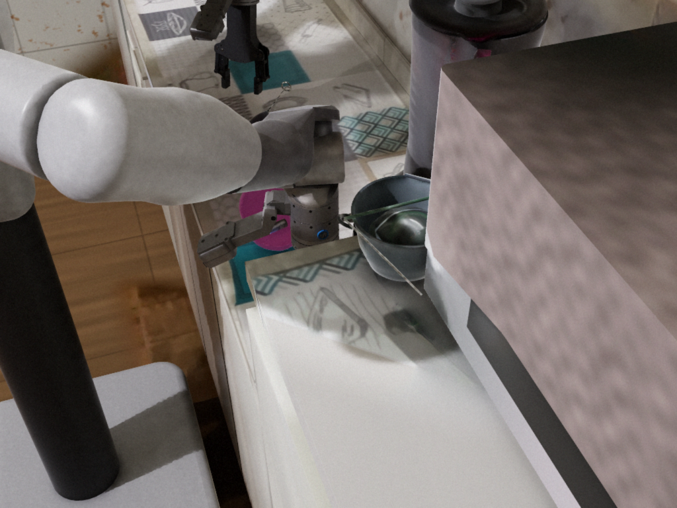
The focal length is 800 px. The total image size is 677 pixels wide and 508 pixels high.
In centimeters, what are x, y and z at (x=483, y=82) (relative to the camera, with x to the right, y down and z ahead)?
(10.9, -12.9, 60.1)

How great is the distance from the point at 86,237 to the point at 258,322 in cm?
174.0

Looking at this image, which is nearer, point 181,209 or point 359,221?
point 359,221

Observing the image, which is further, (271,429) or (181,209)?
(181,209)

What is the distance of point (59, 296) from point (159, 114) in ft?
2.412

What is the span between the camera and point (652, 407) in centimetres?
44.5

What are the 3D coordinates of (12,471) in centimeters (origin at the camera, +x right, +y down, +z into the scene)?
(-63.6, 42.3, 155.4)

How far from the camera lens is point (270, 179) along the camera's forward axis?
74.6 centimetres

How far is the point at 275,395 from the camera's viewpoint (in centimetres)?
79.4

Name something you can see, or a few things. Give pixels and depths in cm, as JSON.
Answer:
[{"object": "thin straight strip", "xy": [373, 247], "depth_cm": 75.8}]

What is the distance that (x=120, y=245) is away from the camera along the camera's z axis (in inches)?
95.35

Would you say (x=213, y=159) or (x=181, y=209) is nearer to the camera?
(x=213, y=159)

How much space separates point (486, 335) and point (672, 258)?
0.729 ft

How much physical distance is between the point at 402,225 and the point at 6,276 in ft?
2.062

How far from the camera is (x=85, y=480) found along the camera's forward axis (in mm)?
1470

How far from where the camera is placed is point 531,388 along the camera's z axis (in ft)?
1.961

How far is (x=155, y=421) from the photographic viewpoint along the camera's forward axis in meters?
1.641

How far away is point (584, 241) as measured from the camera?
47.3 cm
